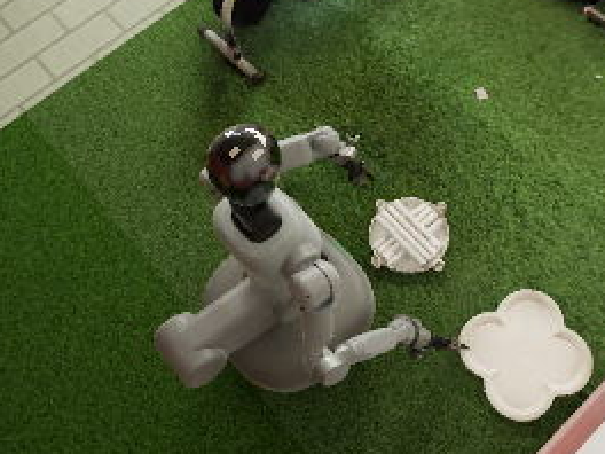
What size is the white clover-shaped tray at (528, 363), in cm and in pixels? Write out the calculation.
Actual size ≈ 36.2 cm
Edge pixels: (497, 312), (554, 397)
Size in the image = √((554 - 497)² + (397 - 312)²) = 102 px
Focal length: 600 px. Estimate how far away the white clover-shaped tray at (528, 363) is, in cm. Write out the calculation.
Depth = focal length × actual size / size in the image = 600 × 36.2 / 102 = 212.9 cm
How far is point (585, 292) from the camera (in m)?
2.33
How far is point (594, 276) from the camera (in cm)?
234.9
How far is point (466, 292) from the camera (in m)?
2.34
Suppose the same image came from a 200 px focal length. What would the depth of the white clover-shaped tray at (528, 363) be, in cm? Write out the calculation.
Depth = focal length × actual size / size in the image = 200 × 36.2 / 102 = 71.0 cm
